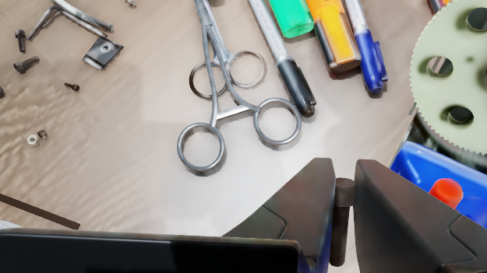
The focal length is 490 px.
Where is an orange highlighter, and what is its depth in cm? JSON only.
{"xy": [335, 27], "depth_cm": 33.5}
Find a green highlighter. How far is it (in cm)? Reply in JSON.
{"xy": [298, 18], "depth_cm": 34.1}
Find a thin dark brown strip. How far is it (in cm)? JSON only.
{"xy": [30, 208], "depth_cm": 32.7}
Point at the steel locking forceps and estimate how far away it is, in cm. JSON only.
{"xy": [210, 126], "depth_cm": 32.9}
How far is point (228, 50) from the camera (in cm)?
35.1
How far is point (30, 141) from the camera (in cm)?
33.9
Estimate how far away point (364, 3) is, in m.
0.359
